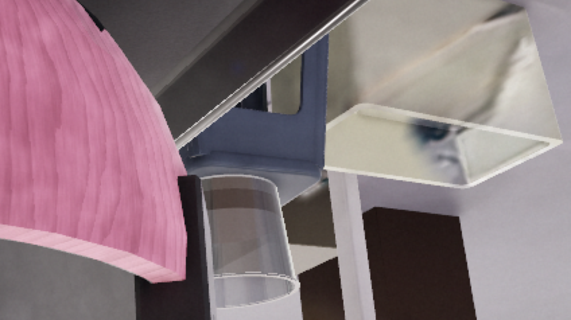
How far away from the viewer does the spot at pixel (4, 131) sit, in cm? 13.3 centimeters
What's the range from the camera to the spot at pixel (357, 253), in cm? 205.7 centimeters
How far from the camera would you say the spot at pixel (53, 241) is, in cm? 13.7 centimeters
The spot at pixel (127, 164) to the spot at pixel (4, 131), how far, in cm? 2.4 centimeters
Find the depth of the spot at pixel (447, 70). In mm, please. 1847 millimeters
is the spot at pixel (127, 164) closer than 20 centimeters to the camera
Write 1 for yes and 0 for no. 1
